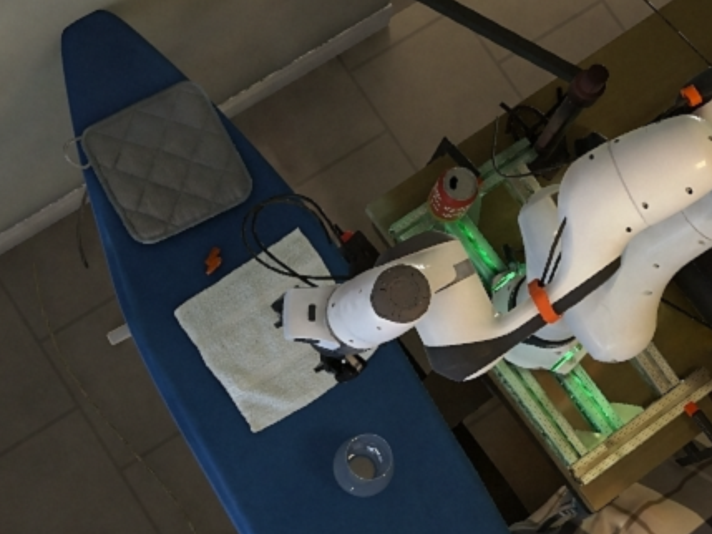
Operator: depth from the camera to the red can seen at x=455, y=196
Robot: About 7.5 ft from the camera.
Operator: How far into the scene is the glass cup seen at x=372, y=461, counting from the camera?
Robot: 7.3 ft or so.
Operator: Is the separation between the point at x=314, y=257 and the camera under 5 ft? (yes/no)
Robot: No.
